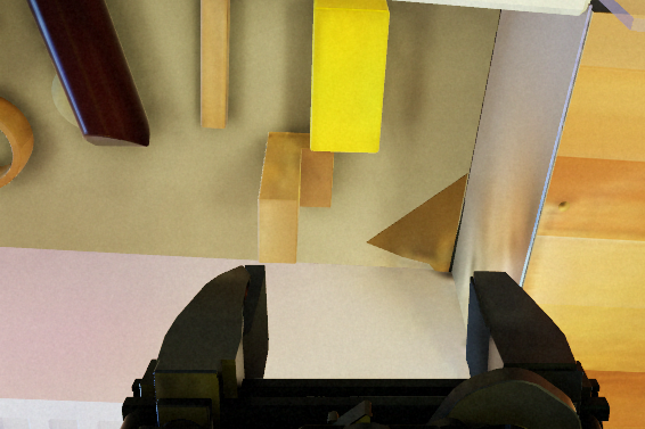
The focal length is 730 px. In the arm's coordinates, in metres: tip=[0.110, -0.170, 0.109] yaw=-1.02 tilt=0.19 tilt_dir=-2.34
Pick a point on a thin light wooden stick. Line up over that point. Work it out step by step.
Thin light wooden stick: pixel (209, 3)
Where the gripper would land: (352, 125)
Offset right in the picture ~ -0.056 m
Offset up in the picture ~ 0.045 m
Picture right, in the arm's axes = (cos(yaw), sin(yaw)) = (cos(-1.02), sin(-1.02)) = (0.523, -0.852)
Picture up, in the arm's axes = (-sin(yaw), cos(yaw)) = (0.852, 0.523)
Move = offset right * picture right + offset up * picture up = -0.056 * (0.523, -0.852) + 0.045 * (0.852, 0.523) = (0.009, 0.071) m
Target = tip + move = (0.110, -0.170) + (0.009, 0.071) = (0.119, -0.099) m
Length of the move = sqrt(0.009**2 + 0.071**2) = 0.072 m
Lined up already (within 0.02 m)? 0.072 >= 0.02, so no
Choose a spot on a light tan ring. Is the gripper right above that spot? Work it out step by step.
Light tan ring: pixel (8, 116)
Where the gripper would land: (352, 125)
Offset right in the picture ~ -0.142 m
Offset up in the picture ~ -0.002 m
Picture right, in the arm's axes = (cos(yaw), sin(yaw)) = (cos(-1.02), sin(-1.02)) = (0.523, -0.852)
Picture up, in the arm's axes = (-sin(yaw), cos(yaw)) = (0.852, 0.523)
Move = offset right * picture right + offset up * picture up = -0.142 * (0.523, -0.852) + (-0.002) * (0.852, 0.523) = (-0.076, 0.120) m
Target = tip + move = (0.110, -0.170) + (-0.076, 0.120) = (0.034, -0.050) m
Length of the move = sqrt((-0.076)**2 + 0.120**2) = 0.142 m
Lined up (within 0.02 m)? 0.142 >= 0.02, so no
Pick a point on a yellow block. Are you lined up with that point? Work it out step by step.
Yellow block: pixel (340, 73)
Where the gripper would land: (352, 125)
Offset right in the picture ~ -0.005 m
Offset up in the picture ~ 0.023 m
Picture right, in the arm's axes = (cos(yaw), sin(yaw)) = (cos(-1.02), sin(-1.02)) = (0.523, -0.852)
Picture up, in the arm's axes = (-sin(yaw), cos(yaw)) = (0.852, 0.523)
Move = offset right * picture right + offset up * picture up = -0.005 * (0.523, -0.852) + 0.023 * (0.852, 0.523) = (0.017, 0.016) m
Target = tip + move = (0.110, -0.170) + (0.017, 0.016) = (0.127, -0.154) m
Length of the move = sqrt(0.017**2 + 0.016**2) = 0.023 m
Lined up (within 0.02 m)? 0.023 >= 0.02, so no
